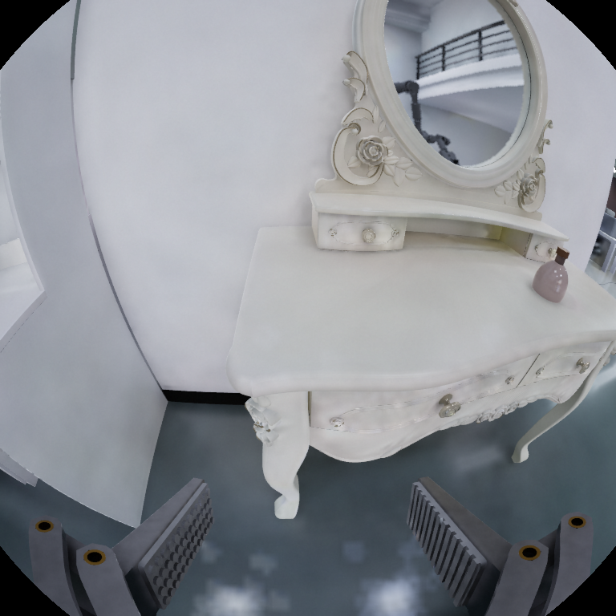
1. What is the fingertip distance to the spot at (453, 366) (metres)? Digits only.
0.230
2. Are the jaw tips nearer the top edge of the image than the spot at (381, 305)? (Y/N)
N.
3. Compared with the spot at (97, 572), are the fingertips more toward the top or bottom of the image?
Top.
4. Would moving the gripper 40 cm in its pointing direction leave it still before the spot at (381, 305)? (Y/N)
N.
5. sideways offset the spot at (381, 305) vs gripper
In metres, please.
right by 0.099
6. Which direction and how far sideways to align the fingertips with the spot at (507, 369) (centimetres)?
right by 32.9
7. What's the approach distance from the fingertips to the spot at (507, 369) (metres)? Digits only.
0.252
